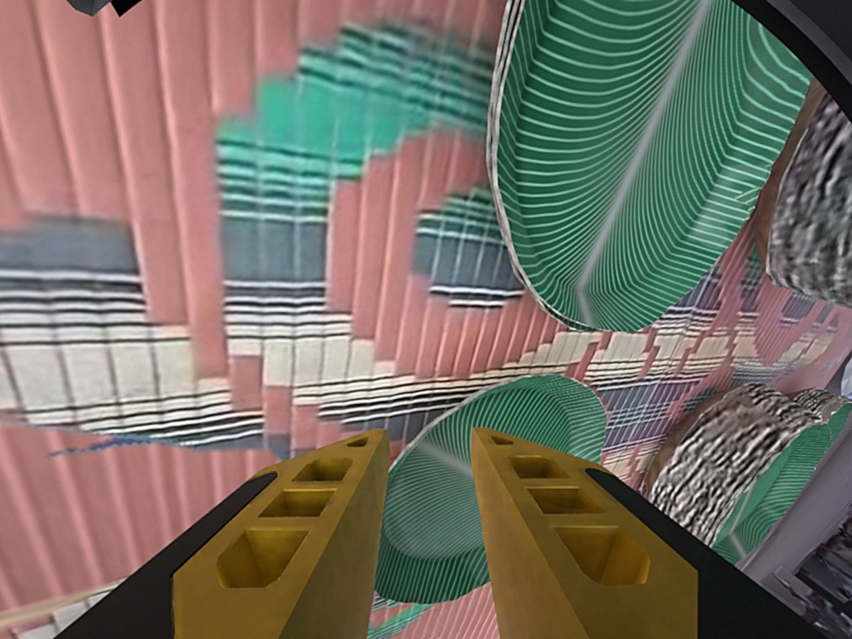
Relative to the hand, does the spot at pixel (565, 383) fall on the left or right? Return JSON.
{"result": "right"}
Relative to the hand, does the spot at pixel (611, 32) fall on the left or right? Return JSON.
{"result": "right"}
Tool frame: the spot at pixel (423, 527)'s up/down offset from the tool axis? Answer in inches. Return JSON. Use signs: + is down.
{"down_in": 10.2}
